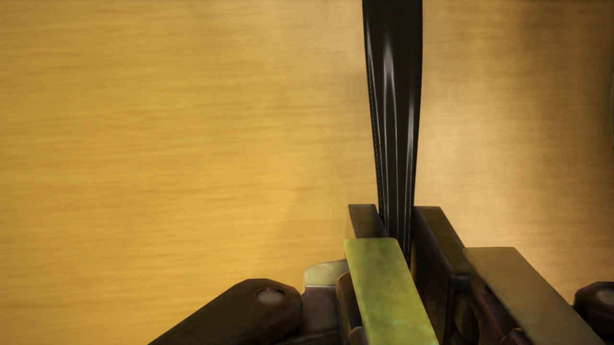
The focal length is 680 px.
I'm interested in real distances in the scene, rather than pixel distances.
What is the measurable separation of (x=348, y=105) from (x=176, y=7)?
6.8 centimetres

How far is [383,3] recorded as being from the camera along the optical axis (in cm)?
17.1

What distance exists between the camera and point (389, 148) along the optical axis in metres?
0.17

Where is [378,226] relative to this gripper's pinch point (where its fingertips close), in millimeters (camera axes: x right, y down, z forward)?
(-5, -5, -18)

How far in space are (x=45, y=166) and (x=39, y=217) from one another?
1.7 cm

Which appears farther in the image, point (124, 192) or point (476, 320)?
point (124, 192)

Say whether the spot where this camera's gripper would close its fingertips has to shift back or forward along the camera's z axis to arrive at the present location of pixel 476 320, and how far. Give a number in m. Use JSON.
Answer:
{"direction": "back", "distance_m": 0.047}

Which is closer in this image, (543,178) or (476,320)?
(476,320)

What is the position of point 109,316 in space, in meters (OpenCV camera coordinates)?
(-0.066, 0.048, 0.226)

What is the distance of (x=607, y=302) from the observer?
0.392 ft

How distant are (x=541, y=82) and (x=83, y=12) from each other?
160mm

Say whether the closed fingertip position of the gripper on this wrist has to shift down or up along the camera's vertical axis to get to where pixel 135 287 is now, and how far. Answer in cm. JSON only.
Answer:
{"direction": "down", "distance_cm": 2.1}

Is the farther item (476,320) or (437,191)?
(437,191)

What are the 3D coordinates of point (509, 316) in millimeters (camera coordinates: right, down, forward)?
(34, 24, 113)

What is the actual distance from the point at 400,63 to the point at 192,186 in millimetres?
92

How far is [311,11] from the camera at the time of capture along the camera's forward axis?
0.23 metres

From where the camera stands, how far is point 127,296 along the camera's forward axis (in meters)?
0.23

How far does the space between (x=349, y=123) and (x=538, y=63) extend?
2.78 inches

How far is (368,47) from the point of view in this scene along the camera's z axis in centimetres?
16.9

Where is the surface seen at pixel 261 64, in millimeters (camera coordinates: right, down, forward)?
(-16, -37, 232)

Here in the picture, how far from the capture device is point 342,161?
9.17 inches

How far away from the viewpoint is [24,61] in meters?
0.23

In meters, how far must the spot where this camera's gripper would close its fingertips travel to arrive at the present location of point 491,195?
0.08

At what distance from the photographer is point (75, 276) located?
0.23 m
